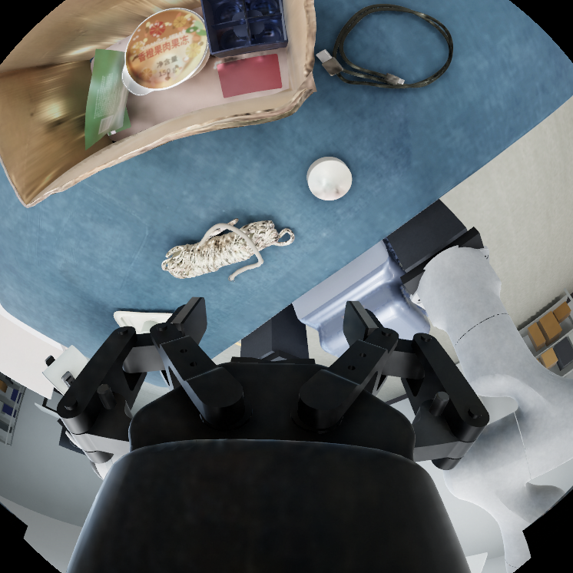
the red rectangle seen at <246, 70> depth (centimetres) ... 18.4
true distance the green sachet seen at <101, 117> to the orange jelly cup seen at <164, 43> (centimetres) ... 8.6
sensor-to-pixel <445, 126> distance (centimetres) ... 22.7
